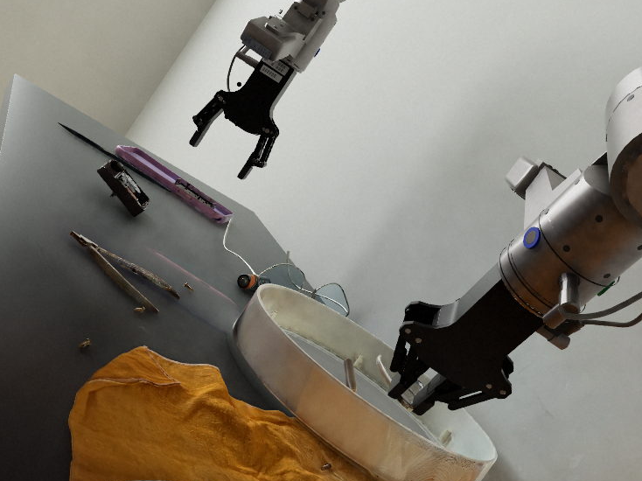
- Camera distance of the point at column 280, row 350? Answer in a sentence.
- The depth of the point at column 280, row 350 is 18.6 in.
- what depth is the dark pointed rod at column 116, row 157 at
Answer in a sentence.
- In this image, the depth of the dark pointed rod at column 116, row 157 is roughly 32.9 in.
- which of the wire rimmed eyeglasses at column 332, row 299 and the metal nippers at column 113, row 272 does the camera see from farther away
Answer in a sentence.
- Between the metal nippers at column 113, row 272 and the wire rimmed eyeglasses at column 332, row 299, the one that lies farther from the camera is the wire rimmed eyeglasses.
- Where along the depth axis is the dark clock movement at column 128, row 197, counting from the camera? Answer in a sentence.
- From the viewpoint of this photo, the dark clock movement at column 128, row 197 is 25.9 in away.
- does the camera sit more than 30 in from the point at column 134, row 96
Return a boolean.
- True
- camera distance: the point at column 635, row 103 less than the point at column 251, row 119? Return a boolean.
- True
